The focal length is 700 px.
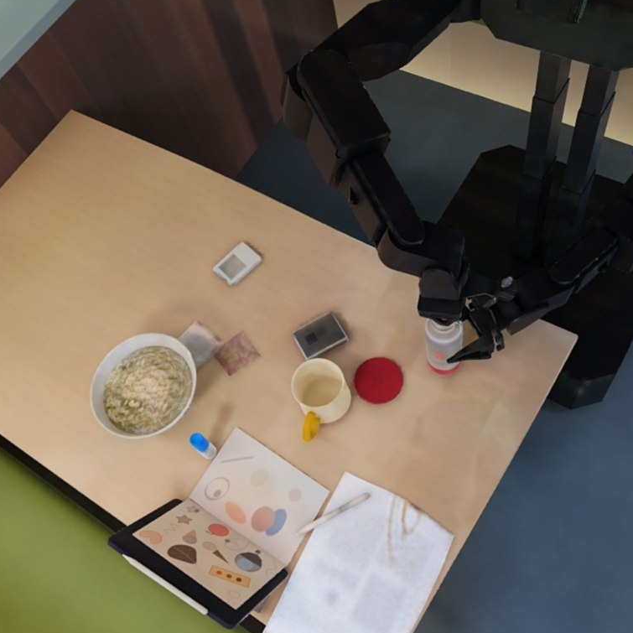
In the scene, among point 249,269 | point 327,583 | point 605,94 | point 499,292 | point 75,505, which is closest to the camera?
point 499,292

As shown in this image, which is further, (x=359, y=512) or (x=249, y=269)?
(x=249, y=269)

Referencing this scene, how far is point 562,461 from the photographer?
1907 mm

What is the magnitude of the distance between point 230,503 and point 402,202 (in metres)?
0.641

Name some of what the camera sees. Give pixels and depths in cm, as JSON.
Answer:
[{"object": "large white paper sheet", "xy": [391, 537], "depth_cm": 118.7}, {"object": "white bowl", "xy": [157, 393], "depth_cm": 129.8}, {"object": "black tablet", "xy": [138, 549], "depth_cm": 112.4}, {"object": "cream mug", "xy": [310, 391], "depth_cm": 133.1}, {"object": "illustrated booklet", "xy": [211, 545], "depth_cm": 118.3}, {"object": "red round coaster", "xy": [366, 380], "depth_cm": 132.1}]

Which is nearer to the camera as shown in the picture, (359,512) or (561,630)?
(359,512)

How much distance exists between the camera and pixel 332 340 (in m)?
1.355

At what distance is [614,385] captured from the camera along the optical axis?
1.976 meters

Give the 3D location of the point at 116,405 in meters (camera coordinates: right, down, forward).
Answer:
(-0.373, 0.165, 1.306)

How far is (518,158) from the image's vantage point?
2072 millimetres

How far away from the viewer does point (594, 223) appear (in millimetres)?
1273

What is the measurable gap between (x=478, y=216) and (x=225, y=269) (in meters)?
0.860

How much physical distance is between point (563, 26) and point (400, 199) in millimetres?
411

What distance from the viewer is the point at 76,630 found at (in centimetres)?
149.0

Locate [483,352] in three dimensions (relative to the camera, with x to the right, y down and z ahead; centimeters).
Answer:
(29.3, 6.3, 123.3)

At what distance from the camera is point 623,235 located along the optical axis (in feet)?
4.070

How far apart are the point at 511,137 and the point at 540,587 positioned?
1.458 metres

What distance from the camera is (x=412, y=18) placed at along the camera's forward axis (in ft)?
3.519
